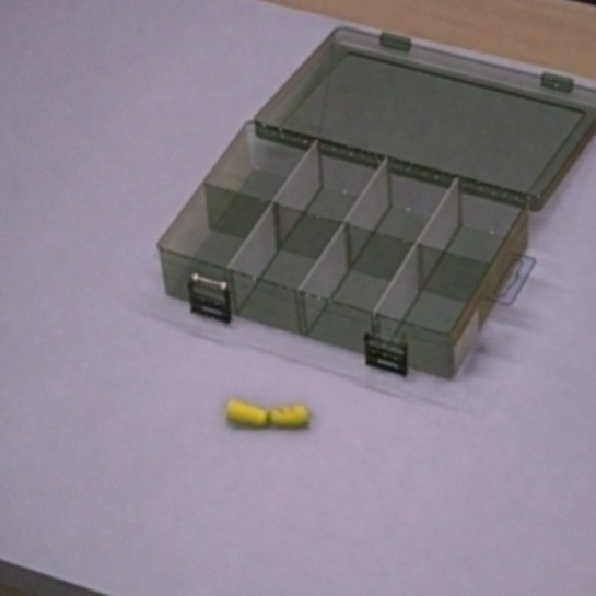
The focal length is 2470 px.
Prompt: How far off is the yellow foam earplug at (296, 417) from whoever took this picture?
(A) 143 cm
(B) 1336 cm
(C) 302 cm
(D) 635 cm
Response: A

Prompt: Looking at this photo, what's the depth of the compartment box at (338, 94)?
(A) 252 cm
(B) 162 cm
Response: B

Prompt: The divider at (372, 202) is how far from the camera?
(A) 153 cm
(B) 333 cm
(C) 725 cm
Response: A

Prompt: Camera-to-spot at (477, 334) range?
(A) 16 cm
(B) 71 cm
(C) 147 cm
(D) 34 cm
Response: C

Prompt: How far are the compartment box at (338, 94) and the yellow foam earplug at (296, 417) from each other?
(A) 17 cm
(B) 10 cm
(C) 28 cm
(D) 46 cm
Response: C

